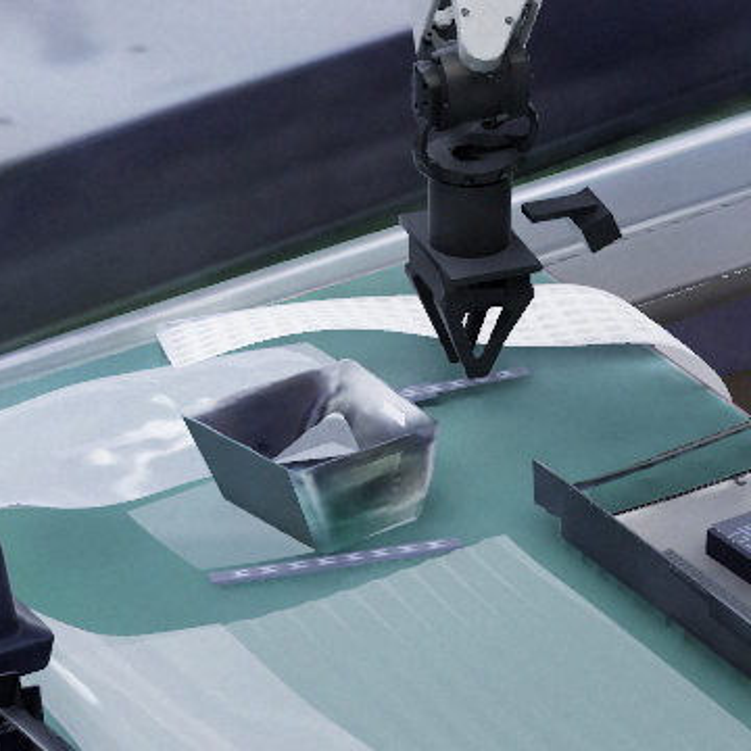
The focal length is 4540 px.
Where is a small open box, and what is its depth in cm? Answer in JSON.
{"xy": [332, 516], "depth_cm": 295.7}
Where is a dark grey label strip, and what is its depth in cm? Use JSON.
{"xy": [412, 393], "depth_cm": 313.4}
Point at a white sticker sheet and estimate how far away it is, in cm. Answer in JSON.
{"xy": [184, 334], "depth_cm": 321.7}
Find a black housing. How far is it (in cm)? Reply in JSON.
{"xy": [660, 551], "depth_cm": 285.6}
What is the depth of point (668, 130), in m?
3.49
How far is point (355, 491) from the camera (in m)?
2.97
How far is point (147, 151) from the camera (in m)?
3.23
